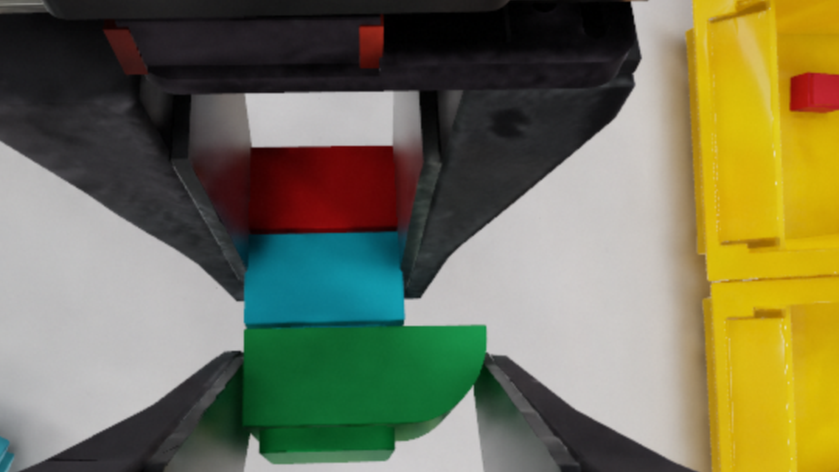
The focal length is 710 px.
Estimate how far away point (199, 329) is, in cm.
25.4
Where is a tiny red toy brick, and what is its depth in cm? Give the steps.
Pixel: (818, 97)
Endpoints: (816, 112), (819, 73)
Span in pixels = sqrt((819 - 816)^2 + (112 - 73)^2) = 39 px
Real span ≈ 1.8 cm
Distance = focal length * real span / span in pixels = 710 * 1.8 / 39 = 32.8 cm
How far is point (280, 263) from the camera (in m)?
0.143
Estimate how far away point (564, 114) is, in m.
0.094
